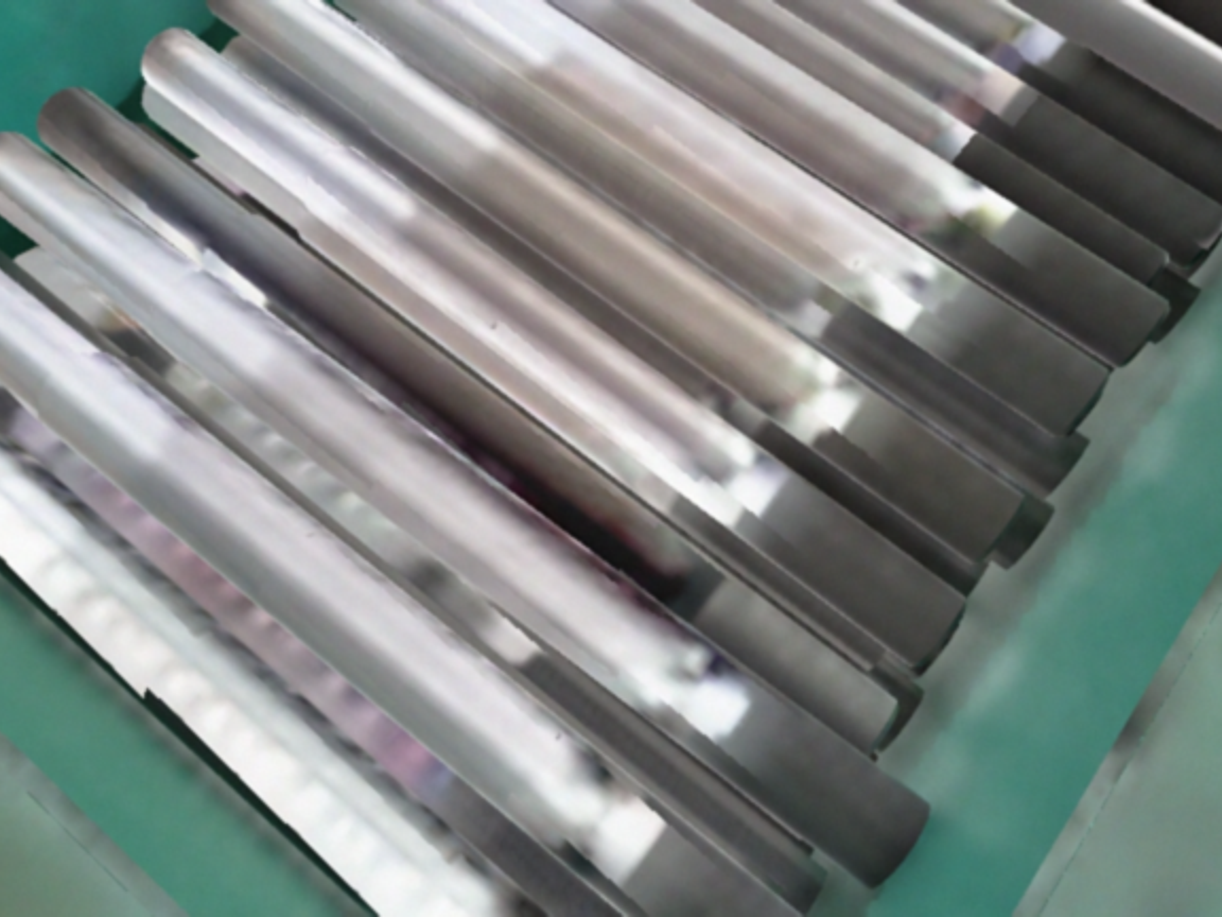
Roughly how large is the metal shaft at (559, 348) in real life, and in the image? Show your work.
Actual span ~ 13.7 cm
Edges: (150, 41), (946, 638)
Span in pixels = sqrt((946 - 150)**2 + (638 - 41)**2) = 995 px
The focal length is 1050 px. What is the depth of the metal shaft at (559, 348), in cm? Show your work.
Depth = focal length * actual span / span in pixels = 1050 * 13.7 / 995 = 14.5 cm
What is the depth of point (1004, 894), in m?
0.078
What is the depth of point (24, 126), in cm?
17.5
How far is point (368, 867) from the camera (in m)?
0.099
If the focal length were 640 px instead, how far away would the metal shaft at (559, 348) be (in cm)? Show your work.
Depth = focal length * actual span / span in pixels = 640 * 13.7 / 995 = 8.8 cm
